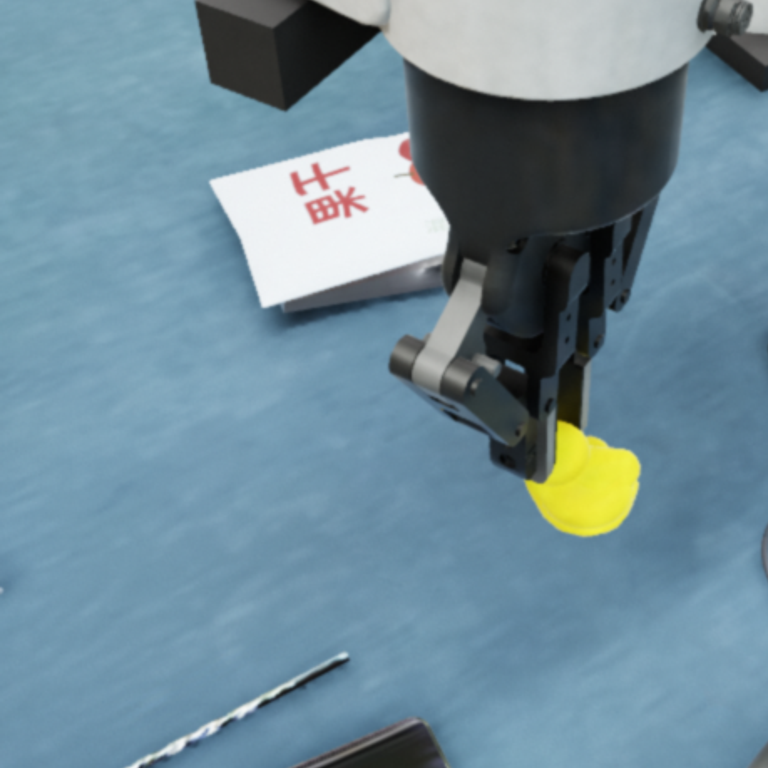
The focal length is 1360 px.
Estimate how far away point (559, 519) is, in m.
0.470
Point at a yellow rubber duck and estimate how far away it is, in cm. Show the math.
Pixel: (579, 497)
Edge pixels: (560, 530), (602, 440)
Size in the image = √((602 − 560)² + (530 − 440)²) = 99 px
True size ≈ 3.5 cm
Distance = focal length × true size ÷ size in the image = 1360 × 3.5 ÷ 99 = 48.1 cm
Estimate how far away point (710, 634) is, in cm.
55.7
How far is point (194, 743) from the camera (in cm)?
52.2
